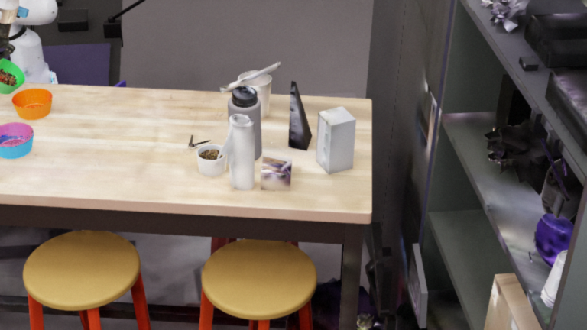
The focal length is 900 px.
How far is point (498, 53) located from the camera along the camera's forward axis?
200.4cm

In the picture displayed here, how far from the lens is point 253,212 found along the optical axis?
2.349 meters

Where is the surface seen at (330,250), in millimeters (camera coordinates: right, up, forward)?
(153, -351, 3698)

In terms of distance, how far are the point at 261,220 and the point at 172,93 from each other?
66.1 centimetres

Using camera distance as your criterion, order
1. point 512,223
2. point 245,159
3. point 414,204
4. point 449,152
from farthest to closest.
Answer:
point 414,204 → point 449,152 → point 245,159 → point 512,223

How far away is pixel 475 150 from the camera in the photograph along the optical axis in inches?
91.71

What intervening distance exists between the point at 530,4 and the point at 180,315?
1.512 meters

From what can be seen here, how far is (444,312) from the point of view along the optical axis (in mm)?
2772

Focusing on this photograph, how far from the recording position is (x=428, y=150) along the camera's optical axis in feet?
8.601

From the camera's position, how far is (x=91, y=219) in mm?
2407

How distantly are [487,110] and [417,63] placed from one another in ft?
1.004

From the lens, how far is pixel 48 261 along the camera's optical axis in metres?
2.619

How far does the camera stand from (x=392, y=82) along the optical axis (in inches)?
119.58

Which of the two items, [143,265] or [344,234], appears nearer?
[344,234]

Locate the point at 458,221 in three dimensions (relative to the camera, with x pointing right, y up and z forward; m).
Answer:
(0.484, -0.165, 2.640)

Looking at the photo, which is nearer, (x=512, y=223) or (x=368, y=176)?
(x=512, y=223)

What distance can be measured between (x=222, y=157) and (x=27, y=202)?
1.737ft
